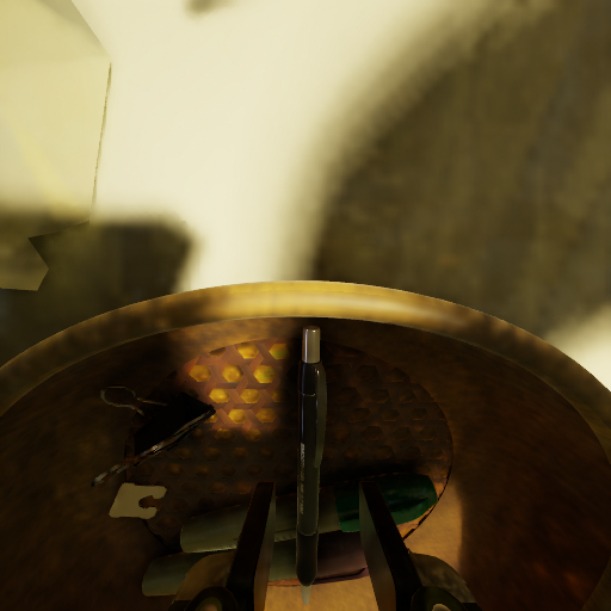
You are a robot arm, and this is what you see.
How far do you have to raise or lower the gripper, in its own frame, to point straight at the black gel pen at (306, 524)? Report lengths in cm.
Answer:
2.1cm down
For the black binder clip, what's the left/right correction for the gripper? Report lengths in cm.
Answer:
7.0cm left
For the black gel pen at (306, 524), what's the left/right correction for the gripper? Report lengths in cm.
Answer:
0.4cm left
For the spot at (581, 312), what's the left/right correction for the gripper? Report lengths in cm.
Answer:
12.8cm right
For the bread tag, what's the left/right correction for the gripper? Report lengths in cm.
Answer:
9.8cm left
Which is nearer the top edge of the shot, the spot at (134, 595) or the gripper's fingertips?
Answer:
the gripper's fingertips
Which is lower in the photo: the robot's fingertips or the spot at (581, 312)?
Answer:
the robot's fingertips
